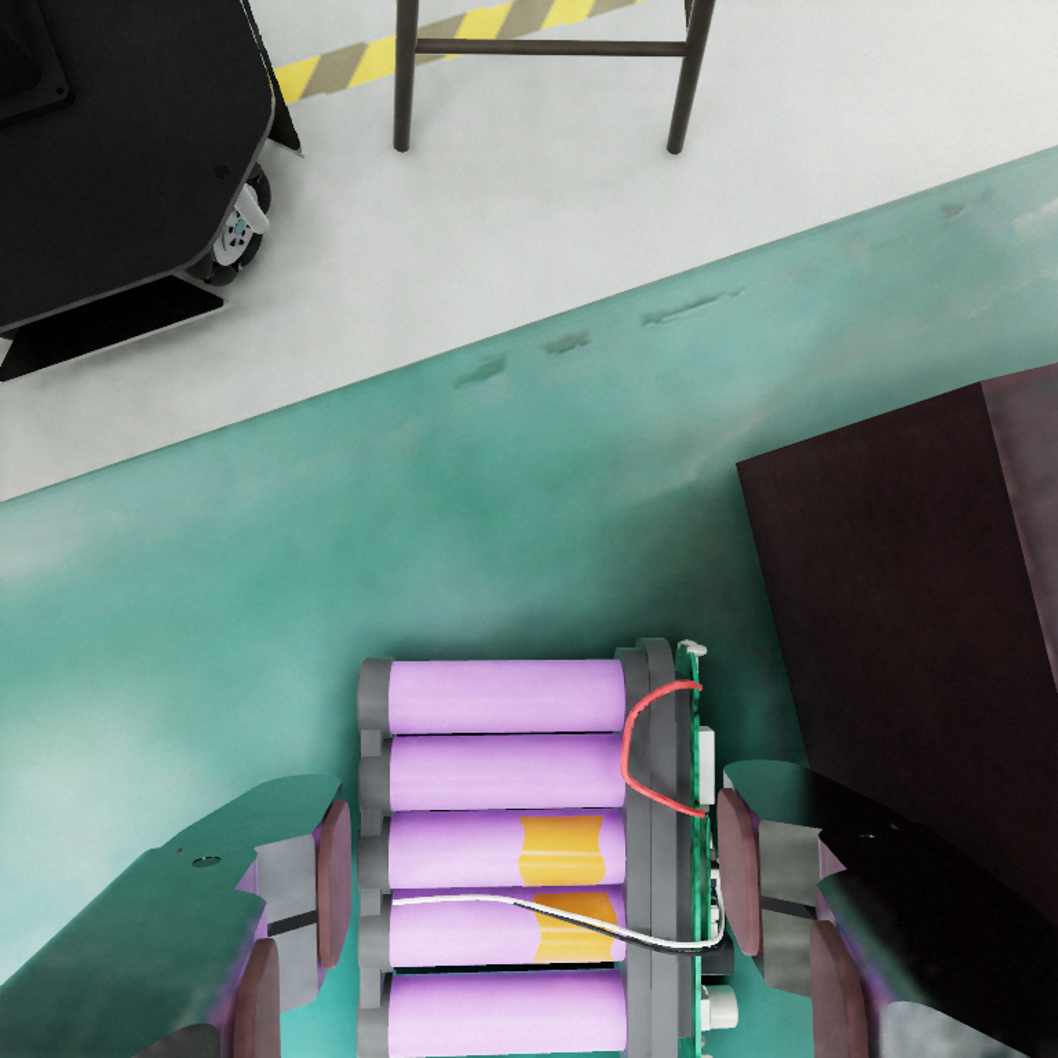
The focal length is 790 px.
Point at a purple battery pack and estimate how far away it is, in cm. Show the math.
Position in the image: (566, 882)
Edges: (546, 660), (546, 1052)
Size in the image = 1052 - 660 = 392 px
True size: about 10.0 cm
Distance from the camera = focal length * true size / size in the image = 790 * 10.0 / 392 = 20.2 cm
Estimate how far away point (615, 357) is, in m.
0.23
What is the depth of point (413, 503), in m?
0.22
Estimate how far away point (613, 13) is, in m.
1.00
